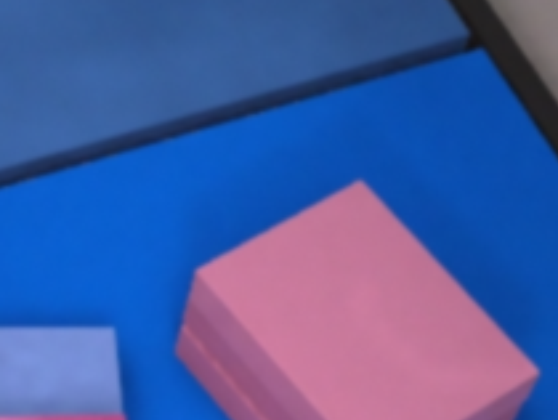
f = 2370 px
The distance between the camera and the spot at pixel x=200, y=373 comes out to 39.3 inches.
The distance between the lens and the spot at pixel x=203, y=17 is 44.5 inches.
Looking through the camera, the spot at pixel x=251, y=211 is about 41.9 inches away.
